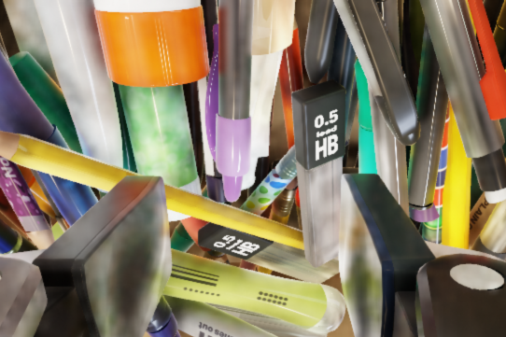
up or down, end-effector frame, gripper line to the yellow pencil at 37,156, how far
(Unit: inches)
up by 0.4 in
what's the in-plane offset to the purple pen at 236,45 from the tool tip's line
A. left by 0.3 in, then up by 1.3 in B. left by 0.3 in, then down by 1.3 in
A.
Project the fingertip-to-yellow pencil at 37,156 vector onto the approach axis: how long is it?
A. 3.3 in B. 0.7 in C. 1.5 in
B.
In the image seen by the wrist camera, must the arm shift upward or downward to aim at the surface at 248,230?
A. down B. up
A.
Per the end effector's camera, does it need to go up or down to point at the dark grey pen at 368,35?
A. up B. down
A.
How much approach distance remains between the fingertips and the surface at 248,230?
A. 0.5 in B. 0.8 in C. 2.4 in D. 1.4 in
C.
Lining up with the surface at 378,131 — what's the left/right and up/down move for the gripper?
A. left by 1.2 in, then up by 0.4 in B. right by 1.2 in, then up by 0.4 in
B.
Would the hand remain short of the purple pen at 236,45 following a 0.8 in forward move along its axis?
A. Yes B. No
A.
